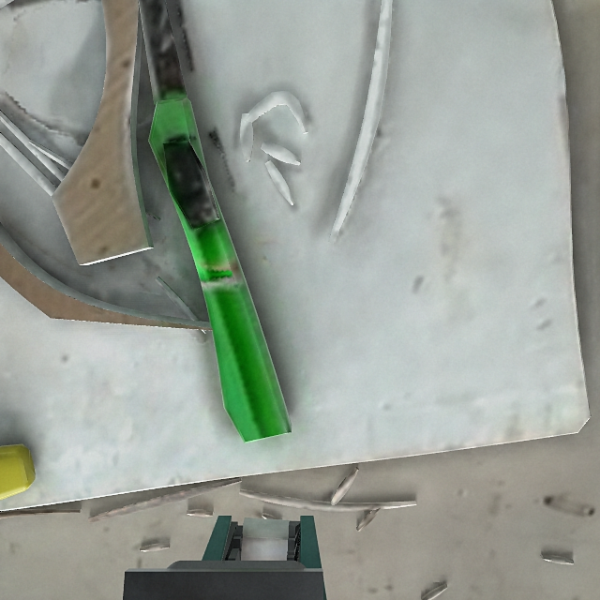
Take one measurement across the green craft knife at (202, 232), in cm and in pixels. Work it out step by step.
Real size ~ 13.6 cm
Edges: (142, 29), (264, 438)
Size in pixels = sqrt((264 - 142)**2 + (438 - 29)**2) = 427 px
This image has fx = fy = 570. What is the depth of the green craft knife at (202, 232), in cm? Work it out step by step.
Distance from the camera = focal length * real size / size in pixels = 570 * 13.6 / 427 = 18.2 cm
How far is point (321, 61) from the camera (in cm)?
18.3
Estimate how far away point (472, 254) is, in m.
0.192
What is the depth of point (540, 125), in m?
0.185
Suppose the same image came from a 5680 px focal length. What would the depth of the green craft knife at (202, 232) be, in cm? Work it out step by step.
Distance from the camera = focal length * real size / size in pixels = 5680 * 13.6 / 427 = 180.9 cm
